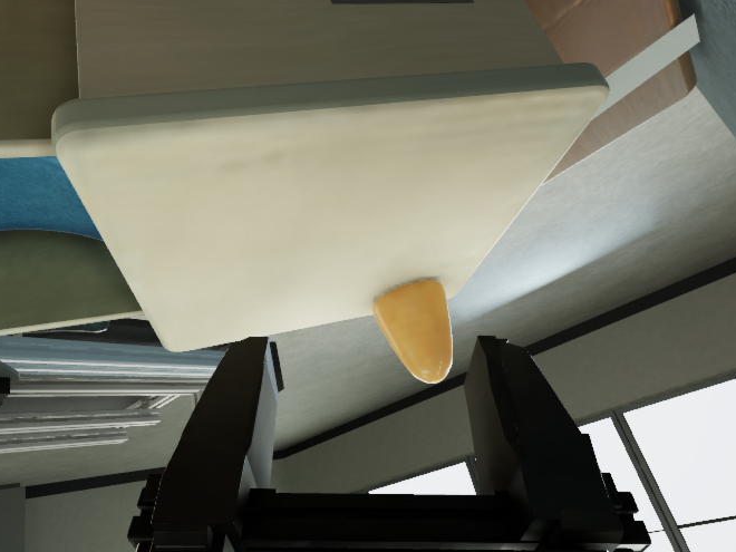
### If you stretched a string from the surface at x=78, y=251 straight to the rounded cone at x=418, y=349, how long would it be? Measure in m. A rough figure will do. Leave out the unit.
0.16

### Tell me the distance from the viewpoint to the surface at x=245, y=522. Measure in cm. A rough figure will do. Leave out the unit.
9

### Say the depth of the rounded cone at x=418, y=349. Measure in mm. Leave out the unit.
219

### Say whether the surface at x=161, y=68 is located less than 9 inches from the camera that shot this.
Yep.

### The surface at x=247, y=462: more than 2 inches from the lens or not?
Yep.

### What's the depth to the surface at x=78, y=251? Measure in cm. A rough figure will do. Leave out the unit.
22

